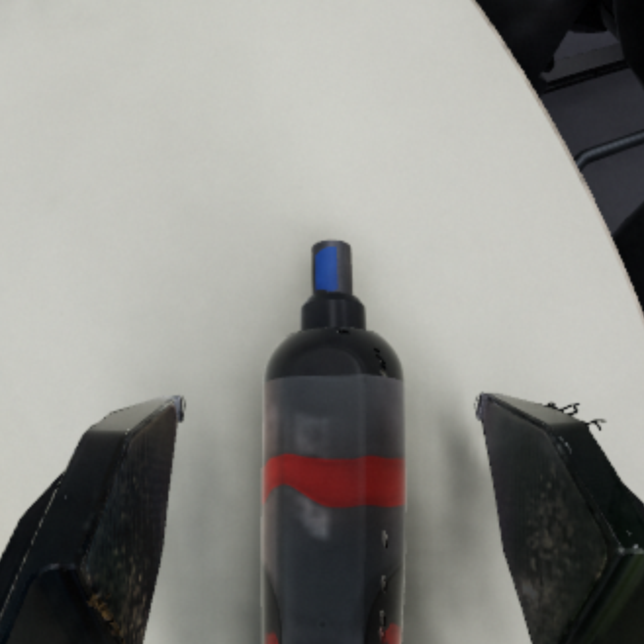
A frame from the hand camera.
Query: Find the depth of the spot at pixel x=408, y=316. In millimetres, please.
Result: 152 millimetres
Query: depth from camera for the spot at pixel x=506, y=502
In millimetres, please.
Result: 91 millimetres
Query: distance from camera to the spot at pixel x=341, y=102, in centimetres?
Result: 17.3 centimetres
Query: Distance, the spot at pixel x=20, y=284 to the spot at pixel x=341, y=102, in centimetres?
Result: 12.7 centimetres
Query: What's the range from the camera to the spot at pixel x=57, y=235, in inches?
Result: 7.0 inches
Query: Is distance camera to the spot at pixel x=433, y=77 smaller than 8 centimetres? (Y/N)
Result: N
